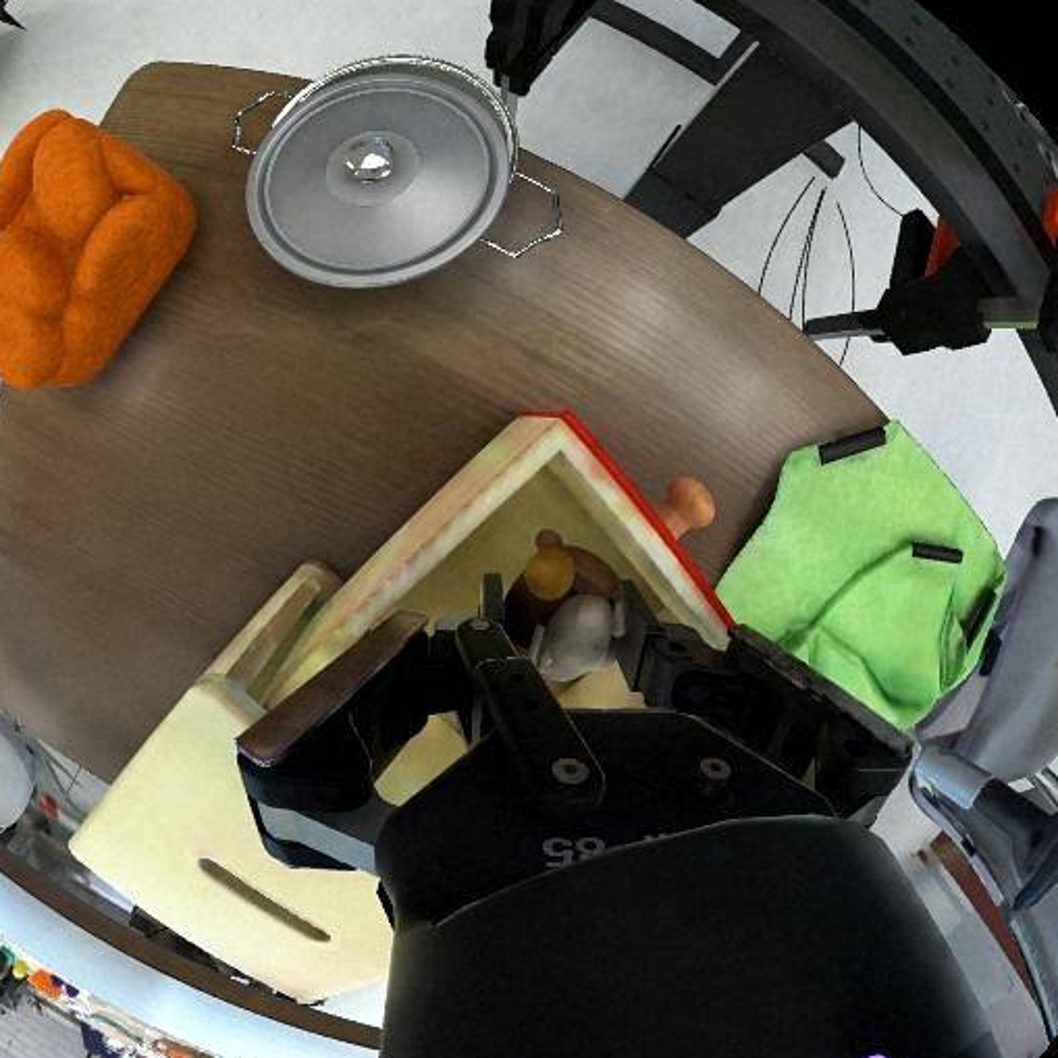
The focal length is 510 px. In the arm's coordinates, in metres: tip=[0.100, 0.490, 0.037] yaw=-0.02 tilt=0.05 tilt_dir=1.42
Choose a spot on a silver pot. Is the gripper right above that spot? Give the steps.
Silver pot: at (443, 73)
Spot straight below the gripper: (539, 560)
Error right in the image ≈ -0.047 m
Error up in the image ≈ 0.205 m
Image right, in the arm's axes = (cos(yaw), sin(yaw)) = (cos(-0.02), sin(-0.02)) = (1.000, -0.020)
Image up, in the arm's axes = (-sin(yaw), cos(yaw)) = (0.020, 1.000)
Move = error right × image right + error up × image up = -0.047 × (1.000, -0.020) + 0.205 × (0.020, 1.000) = (-0.043, 0.206) m
New position = tip + move = (0.100, 0.490) + (-0.043, 0.206) = (0.057, 0.696) m
Length of the move = √((-0.043)² + 0.206²) = 0.210 m
Lined up (within 0.02 m)? 0.210 ≥ 0.02, so no
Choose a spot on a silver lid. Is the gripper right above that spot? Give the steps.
Silver lid: at (381, 177)
Spot straight below the gripper: (539, 560)
Error right in the image ≈ -0.066 m
Error up in the image ≈ 0.149 m
Image right, in the arm's axes = (cos(yaw), sin(yaw)) = (cos(-0.02), sin(-0.02)) = (1.000, -0.020)
Image up, in the arm's axes = (-sin(yaw), cos(yaw)) = (0.020, 1.000)
Move = error right × image right + error up × image up = -0.066 × (1.000, -0.020) + 0.149 × (0.020, 1.000) = (-0.063, 0.150) m
New position = tip + move = (0.100, 0.490) + (-0.063, 0.150) = (0.037, 0.640) m
Length of the move = √((-0.063)² + 0.150²) = 0.163 m
Lined up (within 0.02 m)? 0.163 ≥ 0.02, so no
